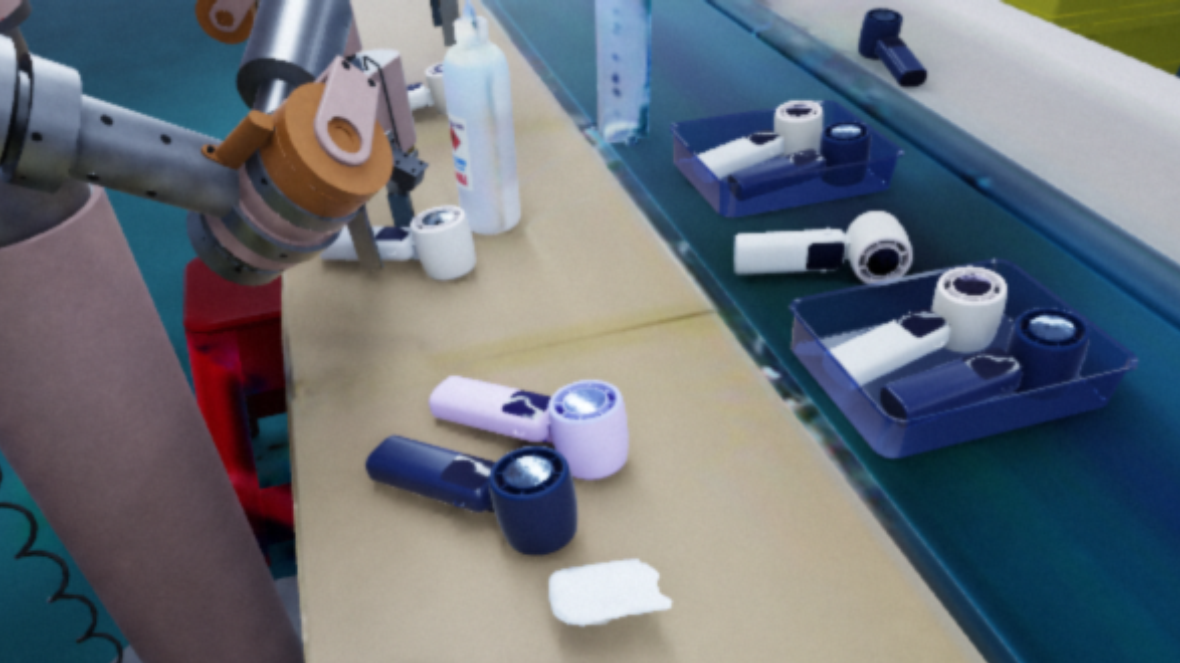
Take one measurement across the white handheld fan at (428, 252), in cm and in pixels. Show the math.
True size ≈ 6.4 cm
Edges: (416, 214), (437, 279)
Size in the image = √((437 - 416)² + (279 - 214)²) = 68 px
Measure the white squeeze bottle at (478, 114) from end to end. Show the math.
True size ≈ 18.4 cm
Edges: (473, 44), (488, 234)
Size in the image = √((488 - 473)² + (234 - 44)²) = 191 px
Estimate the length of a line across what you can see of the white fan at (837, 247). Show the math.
True size ≈ 15.9 cm
Edges: (735, 247), (910, 247)
Size in the image = 910 - 735 = 175 px
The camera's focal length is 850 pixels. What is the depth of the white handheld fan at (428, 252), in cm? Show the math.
Depth = focal length · true size / size in the image = 850 · 6.4 / 68 = 80.0 cm
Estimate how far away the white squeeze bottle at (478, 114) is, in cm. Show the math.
Depth = focal length · true size / size in the image = 850 · 18.4 / 191 = 81.9 cm
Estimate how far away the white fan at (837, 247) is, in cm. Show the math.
Depth = focal length · true size / size in the image = 850 · 15.9 / 175 = 77.2 cm
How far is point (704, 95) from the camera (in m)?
1.19
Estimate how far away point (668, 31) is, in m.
1.41
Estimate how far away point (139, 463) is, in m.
0.82
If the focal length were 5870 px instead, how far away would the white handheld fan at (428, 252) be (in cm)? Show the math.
Depth = focal length · true size / size in the image = 5870 · 6.4 / 68 = 552.5 cm
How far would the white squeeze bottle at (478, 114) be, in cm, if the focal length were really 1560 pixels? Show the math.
Depth = focal length · true size / size in the image = 1560 · 18.4 / 191 = 150.3 cm
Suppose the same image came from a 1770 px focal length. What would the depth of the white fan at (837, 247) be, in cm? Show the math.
Depth = focal length · true size / size in the image = 1770 · 15.9 / 175 = 160.8 cm
